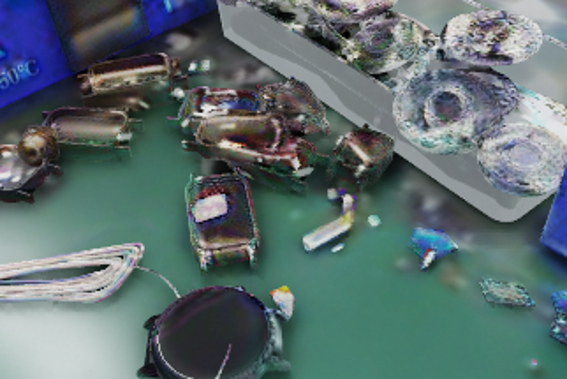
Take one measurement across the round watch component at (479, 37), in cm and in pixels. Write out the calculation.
Real span ≈ 4.9 cm
Edges: (440, 37), (542, 37)
Span in the image = 542 - 440 = 102 px
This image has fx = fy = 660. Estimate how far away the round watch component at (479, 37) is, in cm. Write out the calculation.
Depth = focal length * real span / span in the image = 660 * 4.9 / 102 = 31.7 cm
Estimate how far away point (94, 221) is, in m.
0.29
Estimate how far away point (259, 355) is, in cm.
23.2
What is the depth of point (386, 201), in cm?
30.4
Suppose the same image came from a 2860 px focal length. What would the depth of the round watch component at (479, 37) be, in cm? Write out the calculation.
Depth = focal length * real span / span in the image = 2860 * 4.9 / 102 = 137.4 cm
